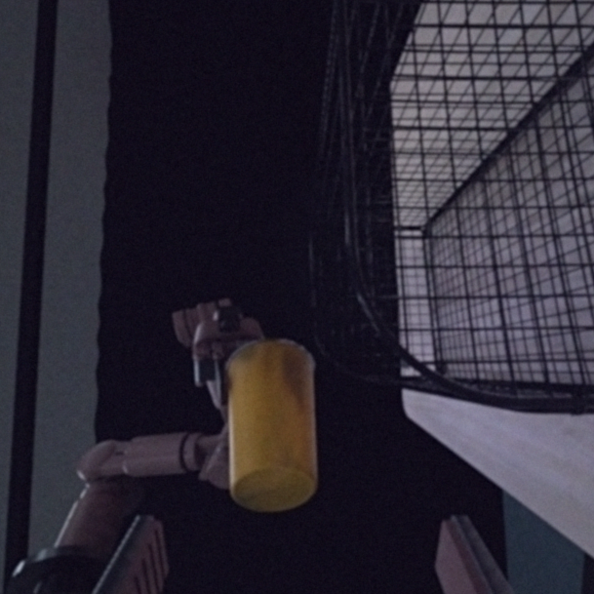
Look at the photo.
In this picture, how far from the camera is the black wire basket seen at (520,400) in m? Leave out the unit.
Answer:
0.124
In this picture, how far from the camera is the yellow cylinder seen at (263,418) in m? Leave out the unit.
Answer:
0.247
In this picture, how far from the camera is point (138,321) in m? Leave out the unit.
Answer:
1.430
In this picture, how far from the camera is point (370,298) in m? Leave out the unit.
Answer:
0.131
